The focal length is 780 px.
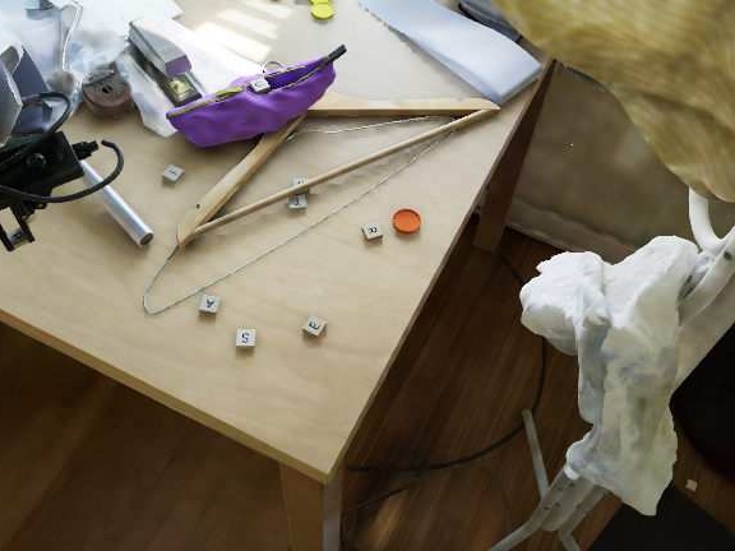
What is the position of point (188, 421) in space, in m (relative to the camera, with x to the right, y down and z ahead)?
(-0.353, 0.288, 1.541)

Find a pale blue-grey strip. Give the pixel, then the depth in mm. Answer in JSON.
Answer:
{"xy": [489, 59], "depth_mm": 1016}

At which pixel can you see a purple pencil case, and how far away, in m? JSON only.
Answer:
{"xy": [295, 93], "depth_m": 0.939}

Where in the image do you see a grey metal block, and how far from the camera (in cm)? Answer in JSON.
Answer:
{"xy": [149, 52], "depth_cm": 96.7}

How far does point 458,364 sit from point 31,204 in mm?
1042

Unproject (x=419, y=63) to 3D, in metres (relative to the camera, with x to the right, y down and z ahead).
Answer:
(0.069, -0.284, 1.044)

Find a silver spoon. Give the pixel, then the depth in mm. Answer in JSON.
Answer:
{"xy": [68, 14], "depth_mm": 1038}

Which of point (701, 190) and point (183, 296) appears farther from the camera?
point (183, 296)

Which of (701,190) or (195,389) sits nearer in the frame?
(701,190)

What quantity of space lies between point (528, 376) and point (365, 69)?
836 millimetres

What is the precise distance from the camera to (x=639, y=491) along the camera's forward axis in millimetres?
618

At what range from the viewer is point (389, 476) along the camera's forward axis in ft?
4.92

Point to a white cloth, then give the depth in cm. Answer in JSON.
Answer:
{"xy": [636, 302], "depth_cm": 57.7}

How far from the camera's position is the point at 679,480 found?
1.52 meters

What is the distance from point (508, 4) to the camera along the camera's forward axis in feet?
1.79

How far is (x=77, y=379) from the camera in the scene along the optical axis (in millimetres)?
1577

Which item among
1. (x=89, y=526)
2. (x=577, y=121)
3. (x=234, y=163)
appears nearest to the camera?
(x=234, y=163)

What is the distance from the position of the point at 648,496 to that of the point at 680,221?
1099 millimetres

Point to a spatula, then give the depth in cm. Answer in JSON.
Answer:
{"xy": [120, 213], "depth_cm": 86.3}

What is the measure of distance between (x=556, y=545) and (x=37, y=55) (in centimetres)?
118.6

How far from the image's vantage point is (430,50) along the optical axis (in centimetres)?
105.6

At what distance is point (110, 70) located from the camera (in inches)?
39.30

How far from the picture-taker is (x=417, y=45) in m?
1.06
